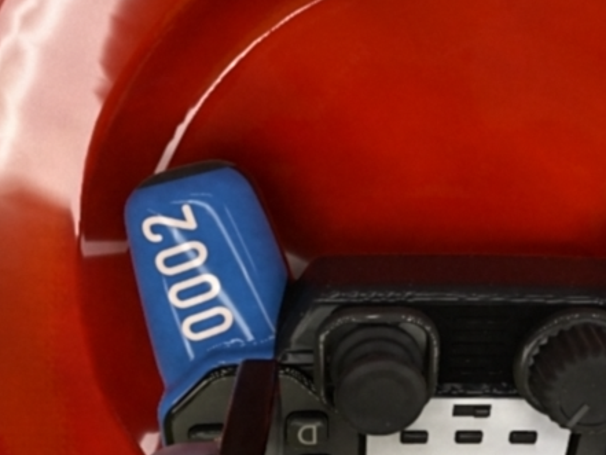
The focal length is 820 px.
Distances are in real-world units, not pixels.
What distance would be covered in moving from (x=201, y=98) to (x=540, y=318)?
91mm

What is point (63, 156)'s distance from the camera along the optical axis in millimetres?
188

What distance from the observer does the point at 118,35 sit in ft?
0.586

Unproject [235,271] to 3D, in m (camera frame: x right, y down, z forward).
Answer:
(-0.014, 0.010, 0.178)

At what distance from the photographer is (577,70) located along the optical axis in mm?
188

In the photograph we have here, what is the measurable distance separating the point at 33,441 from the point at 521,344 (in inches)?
4.92

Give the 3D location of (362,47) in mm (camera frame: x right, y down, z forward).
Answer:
(14, -40, 189)

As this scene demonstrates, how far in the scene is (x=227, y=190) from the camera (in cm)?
18.1

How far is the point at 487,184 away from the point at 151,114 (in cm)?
8.0

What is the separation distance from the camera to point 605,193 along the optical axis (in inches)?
7.76

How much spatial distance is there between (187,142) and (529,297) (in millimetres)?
87

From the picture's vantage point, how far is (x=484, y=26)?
186 millimetres

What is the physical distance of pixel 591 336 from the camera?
0.165m

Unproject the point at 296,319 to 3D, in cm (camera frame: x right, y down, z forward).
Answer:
(-0.1, 2.0, 17.4)

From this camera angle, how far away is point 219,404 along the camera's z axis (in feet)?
0.580

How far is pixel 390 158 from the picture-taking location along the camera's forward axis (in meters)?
0.196
